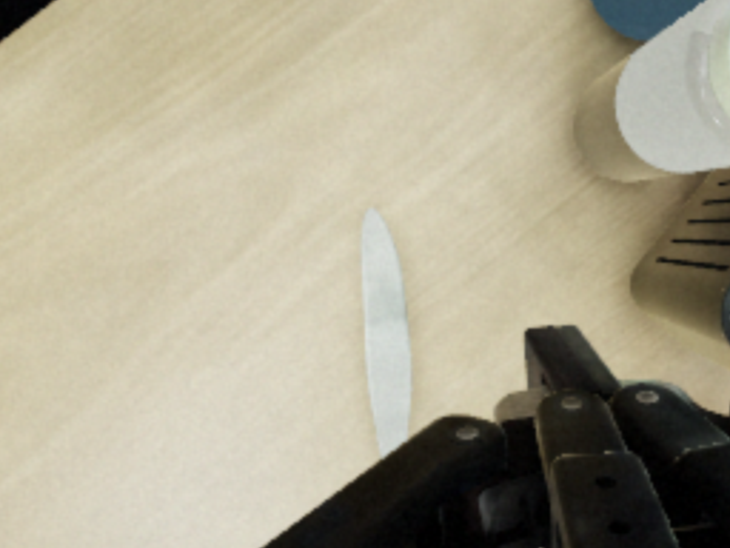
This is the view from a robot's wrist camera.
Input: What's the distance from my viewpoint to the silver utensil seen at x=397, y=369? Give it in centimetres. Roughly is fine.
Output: The camera is 33 centimetres from the silver utensil seen at x=397, y=369.
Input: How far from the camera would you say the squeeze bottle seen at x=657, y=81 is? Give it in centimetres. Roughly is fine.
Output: Maybe 20 centimetres.
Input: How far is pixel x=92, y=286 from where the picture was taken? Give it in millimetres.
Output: About 339 millimetres.
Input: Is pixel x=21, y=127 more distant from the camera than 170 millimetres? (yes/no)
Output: yes
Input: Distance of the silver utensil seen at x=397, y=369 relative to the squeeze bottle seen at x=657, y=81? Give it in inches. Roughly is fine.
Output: 7 inches or so.
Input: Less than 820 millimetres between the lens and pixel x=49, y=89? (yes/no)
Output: yes
